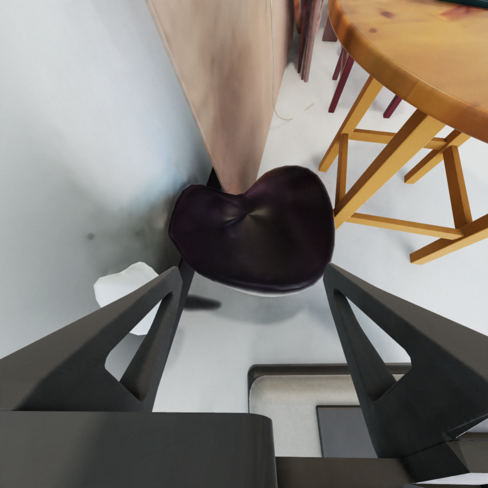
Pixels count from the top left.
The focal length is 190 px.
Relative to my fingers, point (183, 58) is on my left.
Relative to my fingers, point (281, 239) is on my right.
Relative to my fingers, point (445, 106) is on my right.
